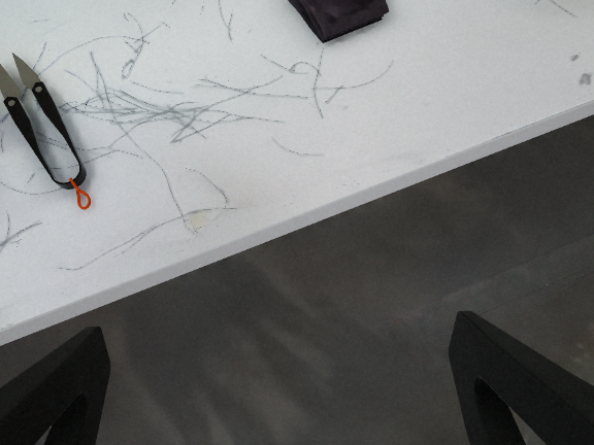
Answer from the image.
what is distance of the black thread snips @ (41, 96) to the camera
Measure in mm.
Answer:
286
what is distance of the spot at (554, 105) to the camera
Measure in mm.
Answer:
303
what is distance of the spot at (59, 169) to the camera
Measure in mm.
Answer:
279
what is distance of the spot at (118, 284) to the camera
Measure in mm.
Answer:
258
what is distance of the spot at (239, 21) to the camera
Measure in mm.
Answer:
318
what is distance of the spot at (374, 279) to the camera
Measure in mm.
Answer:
1018
